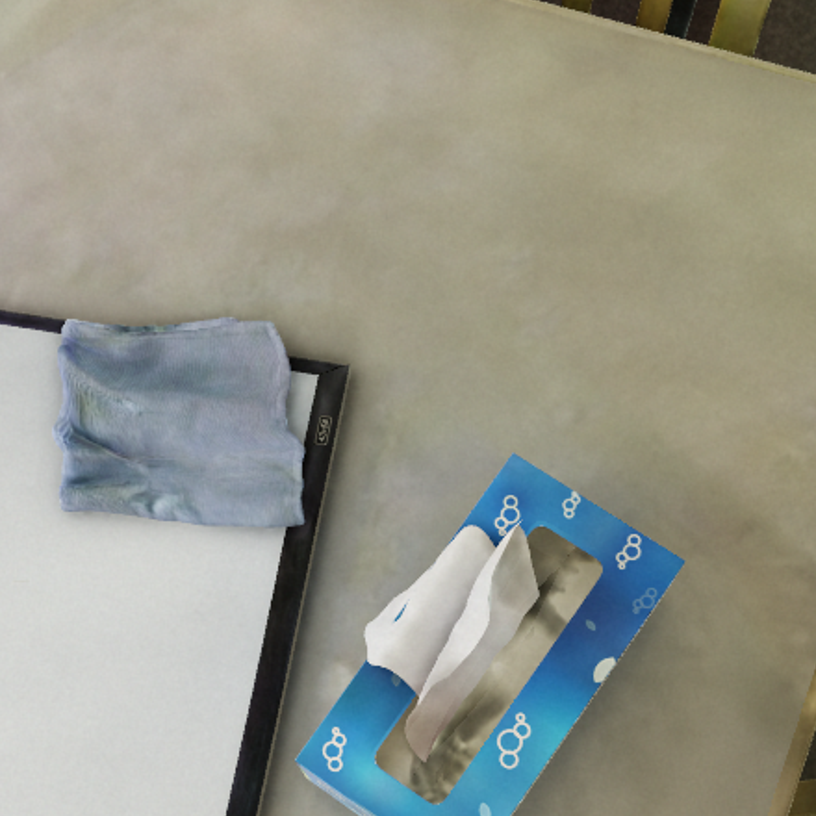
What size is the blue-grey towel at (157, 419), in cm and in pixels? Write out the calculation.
True span ≈ 15.2 cm
Opposite edges: (57, 417), (287, 423)
Span in the image = √((287 − 57)² + (423 − 417)²) = 230 px
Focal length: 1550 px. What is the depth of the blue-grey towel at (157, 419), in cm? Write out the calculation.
Depth = focal length × true span / span in the image = 1550 × 15.2 / 230 = 102.4 cm
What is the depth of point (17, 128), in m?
1.111
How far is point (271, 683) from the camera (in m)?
0.986
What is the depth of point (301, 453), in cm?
100.5
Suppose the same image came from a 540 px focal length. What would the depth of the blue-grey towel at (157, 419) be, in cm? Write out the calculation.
Depth = focal length × true span / span in the image = 540 × 15.2 / 230 = 35.7 cm
